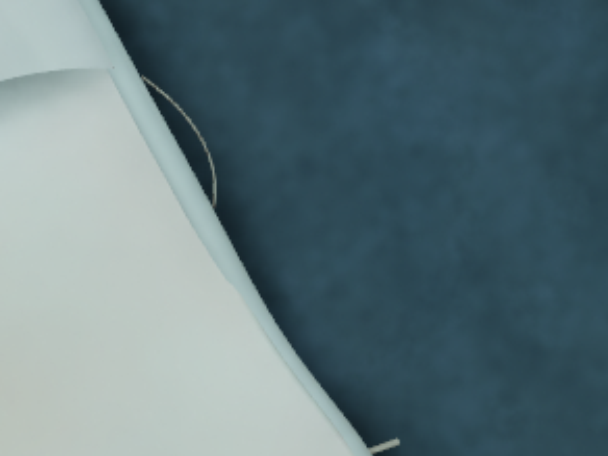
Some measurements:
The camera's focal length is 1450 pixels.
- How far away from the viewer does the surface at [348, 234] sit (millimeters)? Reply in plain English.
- The depth is 269 millimeters.
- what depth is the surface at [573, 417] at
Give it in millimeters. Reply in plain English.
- Depth: 265 millimeters.
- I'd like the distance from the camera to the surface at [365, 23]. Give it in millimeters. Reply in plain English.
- The camera is 275 millimeters from the surface at [365, 23].
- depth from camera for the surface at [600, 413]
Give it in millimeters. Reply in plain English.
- The surface at [600, 413] sits about 266 millimeters away.
